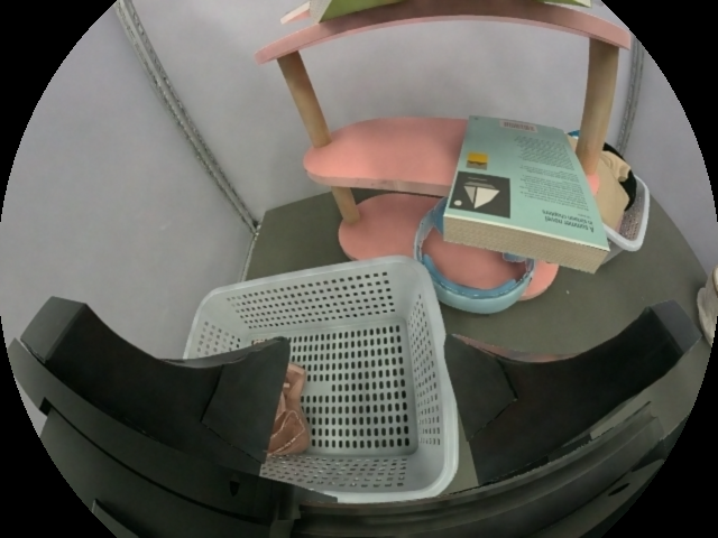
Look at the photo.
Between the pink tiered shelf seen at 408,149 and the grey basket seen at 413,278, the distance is 157 millimetres.
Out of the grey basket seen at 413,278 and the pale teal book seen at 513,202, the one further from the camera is the grey basket.
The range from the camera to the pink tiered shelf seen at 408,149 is 275 millimetres.
